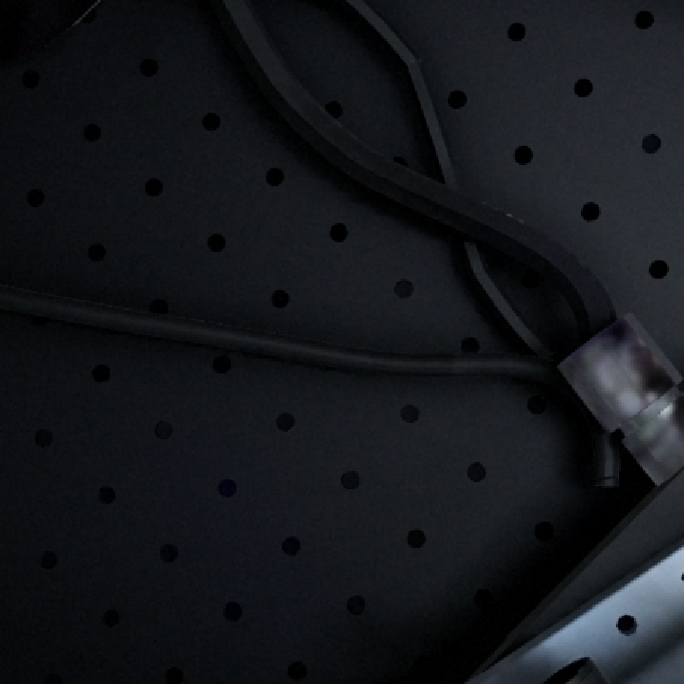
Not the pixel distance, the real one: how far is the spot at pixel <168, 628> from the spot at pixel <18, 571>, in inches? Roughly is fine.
I'd say 2 inches.
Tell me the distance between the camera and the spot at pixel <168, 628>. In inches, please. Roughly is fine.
I'd estimate 16 inches.
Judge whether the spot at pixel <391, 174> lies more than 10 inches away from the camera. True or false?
True.
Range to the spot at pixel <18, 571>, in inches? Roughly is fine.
About 16 inches.
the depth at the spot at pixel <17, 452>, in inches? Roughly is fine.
About 17 inches from the camera.
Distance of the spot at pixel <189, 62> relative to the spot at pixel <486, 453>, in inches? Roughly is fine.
My estimate is 7 inches.
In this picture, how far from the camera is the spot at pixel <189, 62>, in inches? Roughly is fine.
Maybe 17 inches.
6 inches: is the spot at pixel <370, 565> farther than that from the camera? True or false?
True.
